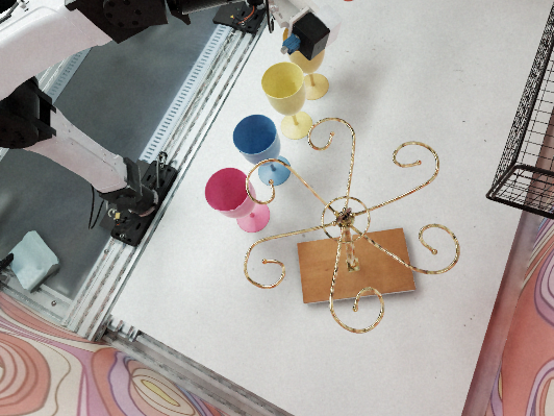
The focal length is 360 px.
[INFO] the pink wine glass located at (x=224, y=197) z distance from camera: 70.9 centimetres.
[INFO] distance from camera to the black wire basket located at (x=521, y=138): 27.8 centimetres.
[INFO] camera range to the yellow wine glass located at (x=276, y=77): 72.8 centimetres.
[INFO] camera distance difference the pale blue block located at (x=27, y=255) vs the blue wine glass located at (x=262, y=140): 13.3 centimetres.
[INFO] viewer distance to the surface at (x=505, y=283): 65.3 centimetres.
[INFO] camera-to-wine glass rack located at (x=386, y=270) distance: 67.3 centimetres.
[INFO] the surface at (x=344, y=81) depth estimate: 84.5 centimetres.
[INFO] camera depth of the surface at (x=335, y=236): 73.7 centimetres.
